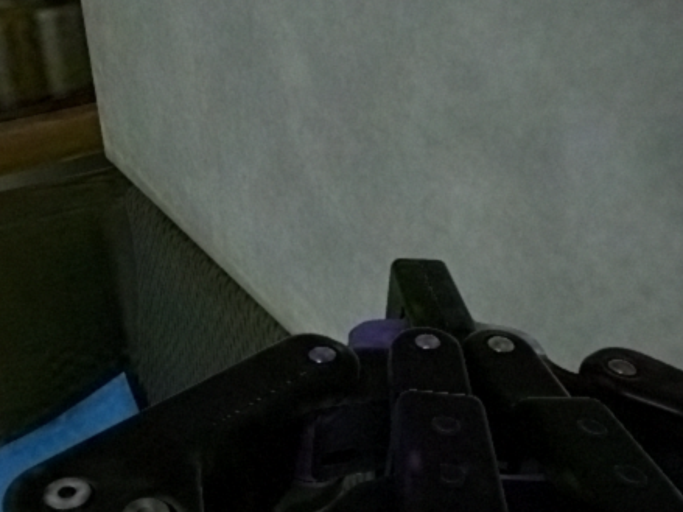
Of pixel [265, 112] and pixel [343, 481], nearest the camera position is pixel [343, 481].
In camera coordinates, pixel [450, 128] has a depth of thirty-one centimetres.
The estimated depth of pixel [25, 500] from the camera is eight centimetres.
Straight-line distance, pixel [53, 368] to pixel [103, 484]: ninety-eight centimetres.
The distance from pixel [450, 128] to pixel [25, 500] is twenty-six centimetres.
Relative to the camera, pixel [53, 368] sits at a depth of ninety-eight centimetres.
